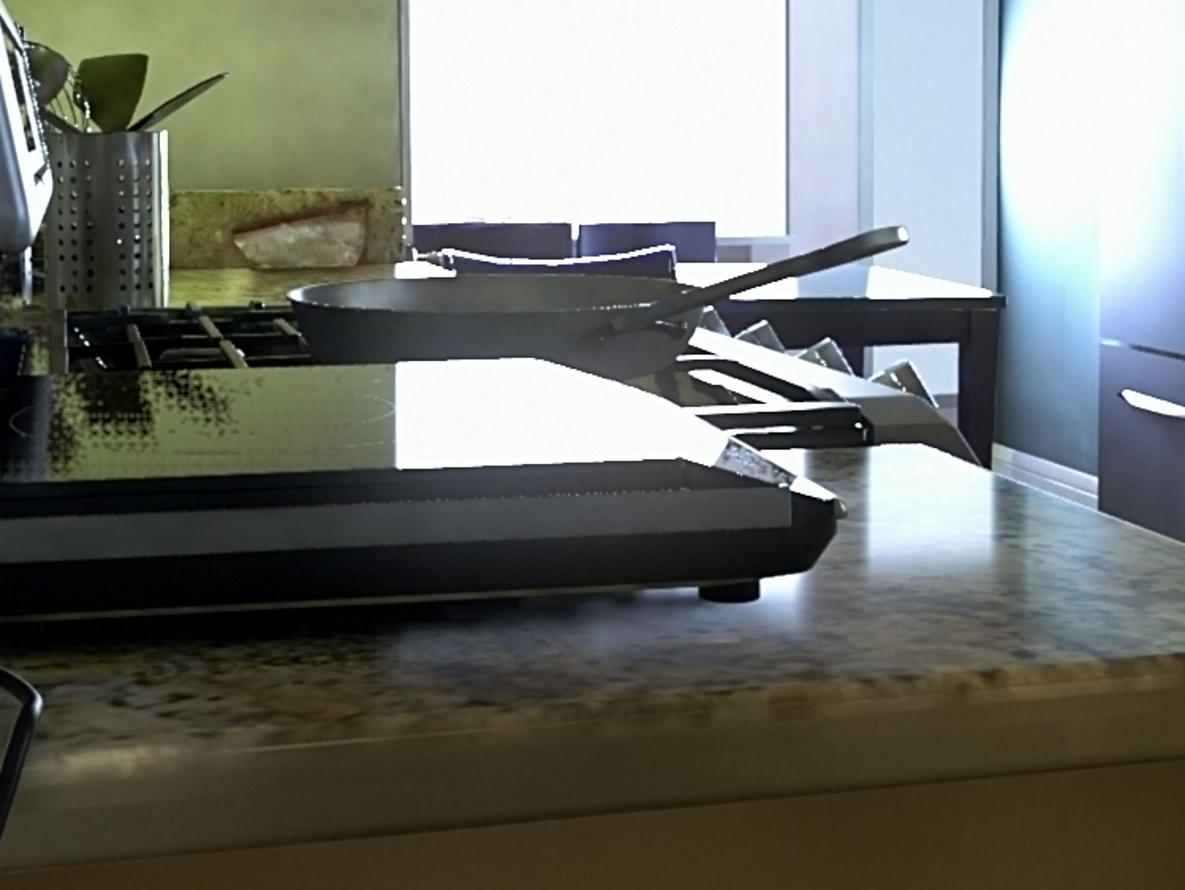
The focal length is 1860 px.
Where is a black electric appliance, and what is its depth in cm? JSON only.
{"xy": [48, 472], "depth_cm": 64.3}
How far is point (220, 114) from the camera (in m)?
2.48
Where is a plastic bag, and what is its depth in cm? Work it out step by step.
Location: (334, 230)
Edges: (245, 256), (363, 230)
Span in pixels = sqrt((363 - 245)**2 + (256 - 230)**2) = 121 px
True span ~ 16.4 cm
Depth = focal length * true span / span in pixels = 1860 * 16.4 / 121 = 252.1 cm
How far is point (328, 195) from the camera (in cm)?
249.1
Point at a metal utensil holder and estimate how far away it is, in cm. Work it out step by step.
Location: (127, 148)
Edges: (44, 225), (167, 223)
Span in pixels = sqrt((167 - 44)**2 + (225 - 223)**2) = 123 px
True span ~ 11.8 cm
Depth = focal length * true span / span in pixels = 1860 * 11.8 / 123 = 178.4 cm
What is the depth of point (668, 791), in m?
0.58
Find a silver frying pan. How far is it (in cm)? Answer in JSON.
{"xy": [367, 331], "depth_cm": 107.0}
